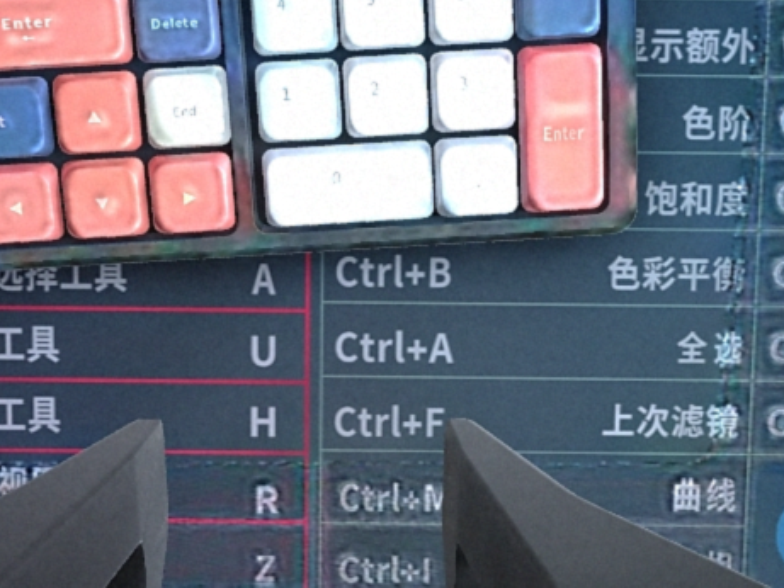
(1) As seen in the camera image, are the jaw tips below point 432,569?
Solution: No.
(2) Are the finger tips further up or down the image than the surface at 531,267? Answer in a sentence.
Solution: The finger tips are further down in the image.
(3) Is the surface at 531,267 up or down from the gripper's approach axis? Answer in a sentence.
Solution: In the gripper's own frame, pointing straight at the surface at 531,267 requires the gripper to move down.
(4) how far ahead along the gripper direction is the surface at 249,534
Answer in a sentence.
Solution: Projected onto the approach axis, the distance from the fingertips to the surface at 249,534 comes to 4.9 inches.
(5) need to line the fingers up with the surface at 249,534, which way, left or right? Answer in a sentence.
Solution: In this image, the surface at 249,534 sits on the gripper's left.
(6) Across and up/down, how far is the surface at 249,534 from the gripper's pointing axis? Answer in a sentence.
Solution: The alignment correction needed for the surface at 249,534 in the end effector's frame is 0.7 inches to the left and 4.1 inches down.
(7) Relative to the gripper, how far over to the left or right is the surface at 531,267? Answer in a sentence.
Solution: Seen from the wrist camera, the surface at 531,267 is offset from the fingertips by 1.9 inches to the right.
